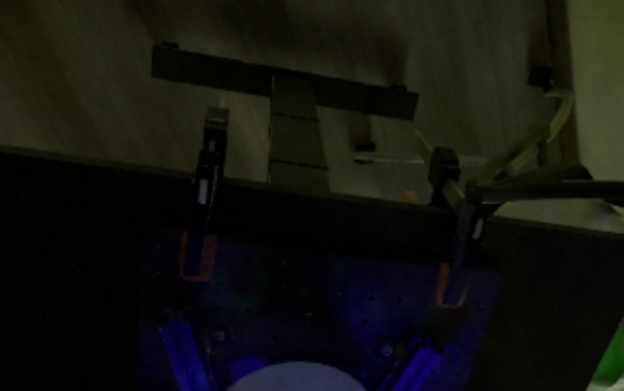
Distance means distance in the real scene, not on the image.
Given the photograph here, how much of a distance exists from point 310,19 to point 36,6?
59.6cm

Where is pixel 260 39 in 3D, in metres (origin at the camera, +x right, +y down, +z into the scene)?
(-0.115, -0.357, 1.322)

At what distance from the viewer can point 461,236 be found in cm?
42.3

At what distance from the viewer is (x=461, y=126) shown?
4.644 feet

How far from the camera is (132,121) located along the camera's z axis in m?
1.385

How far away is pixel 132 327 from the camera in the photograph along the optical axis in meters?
0.481

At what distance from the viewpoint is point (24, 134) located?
1389mm

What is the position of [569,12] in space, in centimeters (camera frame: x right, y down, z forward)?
(57.7, -40.6, 121.7)

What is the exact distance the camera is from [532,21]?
4.336 ft

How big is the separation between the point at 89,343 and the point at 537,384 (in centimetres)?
43.3

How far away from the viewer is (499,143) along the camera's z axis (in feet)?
4.711

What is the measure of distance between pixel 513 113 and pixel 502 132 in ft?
0.176

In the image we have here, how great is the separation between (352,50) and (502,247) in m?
0.952

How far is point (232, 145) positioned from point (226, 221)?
98.7 cm

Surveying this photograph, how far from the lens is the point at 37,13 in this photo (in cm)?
128.9

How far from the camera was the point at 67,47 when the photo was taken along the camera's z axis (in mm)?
1317

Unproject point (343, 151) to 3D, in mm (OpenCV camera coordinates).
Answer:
(86, -112, 1430)

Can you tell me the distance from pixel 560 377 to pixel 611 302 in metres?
0.096
